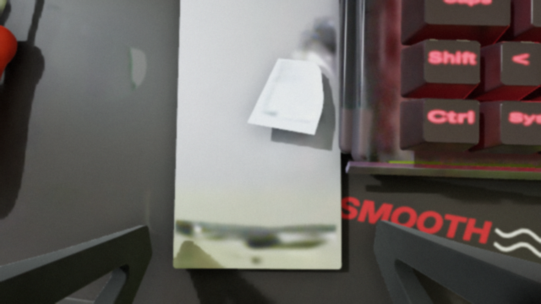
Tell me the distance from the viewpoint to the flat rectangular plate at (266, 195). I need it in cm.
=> 10.3 cm
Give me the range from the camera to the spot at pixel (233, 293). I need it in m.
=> 0.105 m
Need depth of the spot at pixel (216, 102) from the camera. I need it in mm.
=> 107 mm
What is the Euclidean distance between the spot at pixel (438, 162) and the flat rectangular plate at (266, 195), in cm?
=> 7.1 cm
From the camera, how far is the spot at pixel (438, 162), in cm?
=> 9.2 cm
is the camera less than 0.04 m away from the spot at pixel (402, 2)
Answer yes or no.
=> No
